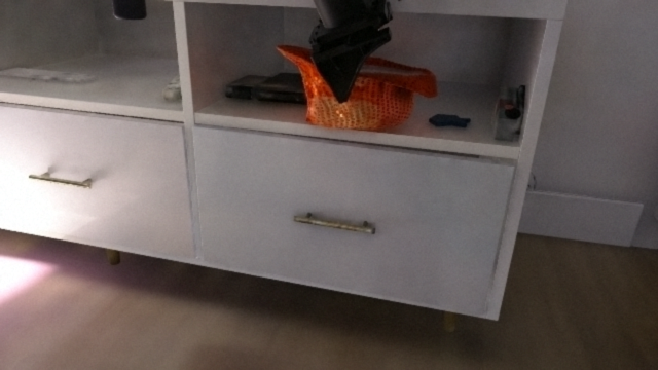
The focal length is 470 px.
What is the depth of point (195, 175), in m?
0.84
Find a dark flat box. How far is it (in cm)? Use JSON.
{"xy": [290, 82], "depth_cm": 91.4}
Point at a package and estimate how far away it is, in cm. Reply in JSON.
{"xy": [503, 114], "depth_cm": 69.2}
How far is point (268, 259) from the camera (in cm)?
85.8
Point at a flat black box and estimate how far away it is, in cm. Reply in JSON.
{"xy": [245, 85], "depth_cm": 87.8}
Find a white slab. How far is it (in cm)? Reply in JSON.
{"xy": [34, 74], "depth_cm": 98.8}
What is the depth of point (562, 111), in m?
1.14
